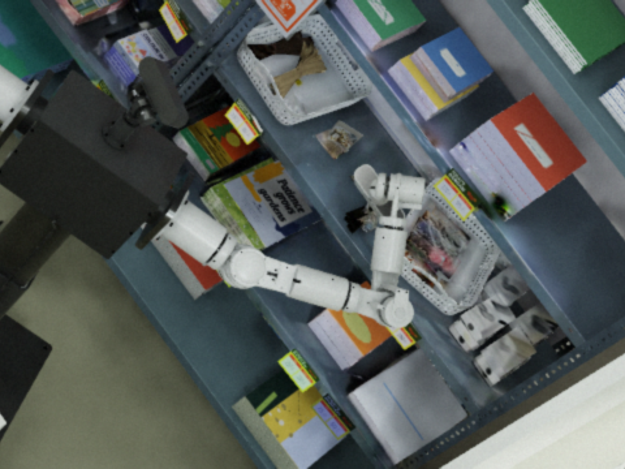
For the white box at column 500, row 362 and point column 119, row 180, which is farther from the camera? the white box at column 500, row 362
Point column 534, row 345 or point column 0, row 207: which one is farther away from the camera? point column 0, row 207
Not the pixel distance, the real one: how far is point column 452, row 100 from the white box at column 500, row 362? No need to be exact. 0.7 m
